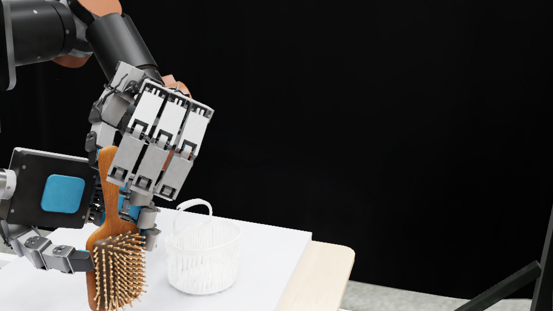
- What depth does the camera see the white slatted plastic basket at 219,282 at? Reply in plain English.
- 1.10 m, roughly.
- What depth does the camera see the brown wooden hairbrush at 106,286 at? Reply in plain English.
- 0.89 m, roughly.
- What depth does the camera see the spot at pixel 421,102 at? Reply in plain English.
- 2.09 m, roughly.
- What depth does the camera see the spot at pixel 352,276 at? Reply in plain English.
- 2.34 m, roughly.
